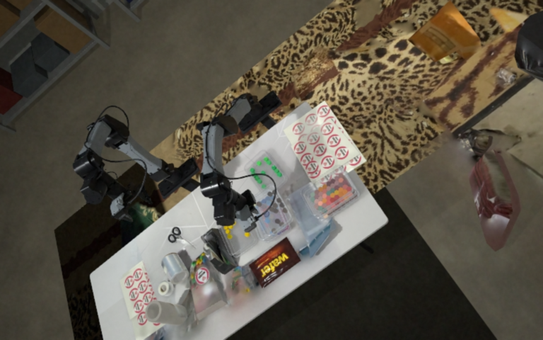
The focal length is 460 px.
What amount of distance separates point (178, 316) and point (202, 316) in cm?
9.1

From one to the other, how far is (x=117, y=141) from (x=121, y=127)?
56mm

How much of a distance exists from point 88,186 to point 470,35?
1.607 metres

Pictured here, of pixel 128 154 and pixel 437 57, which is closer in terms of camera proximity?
pixel 128 154

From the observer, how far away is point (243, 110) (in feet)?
5.788

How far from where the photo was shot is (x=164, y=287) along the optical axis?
73.24 inches

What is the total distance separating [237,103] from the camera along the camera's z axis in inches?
69.53

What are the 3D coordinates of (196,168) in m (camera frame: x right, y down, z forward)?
(-0.323, -0.005, 2.001)

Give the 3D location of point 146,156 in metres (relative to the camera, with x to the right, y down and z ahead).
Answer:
(-0.497, -0.052, 1.839)

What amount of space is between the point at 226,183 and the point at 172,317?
60.3 cm

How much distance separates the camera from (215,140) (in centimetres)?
151.3

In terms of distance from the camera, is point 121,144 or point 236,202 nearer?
point 236,202

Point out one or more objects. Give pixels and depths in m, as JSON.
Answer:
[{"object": "black tape dispenser", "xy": [215, 251], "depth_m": 1.710}, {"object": "sticker sheet", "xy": [312, 154], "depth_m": 1.760}, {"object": "clear plastic container", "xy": [314, 198], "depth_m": 1.619}, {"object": "brown snack bag", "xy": [277, 257], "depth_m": 1.663}, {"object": "white sticker sheets", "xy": [319, 112], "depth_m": 1.820}]

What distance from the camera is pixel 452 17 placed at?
2004 millimetres

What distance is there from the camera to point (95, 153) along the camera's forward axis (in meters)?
1.535

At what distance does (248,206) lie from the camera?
156.3cm

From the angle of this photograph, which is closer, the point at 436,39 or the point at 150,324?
the point at 150,324

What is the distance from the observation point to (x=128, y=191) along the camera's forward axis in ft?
5.147
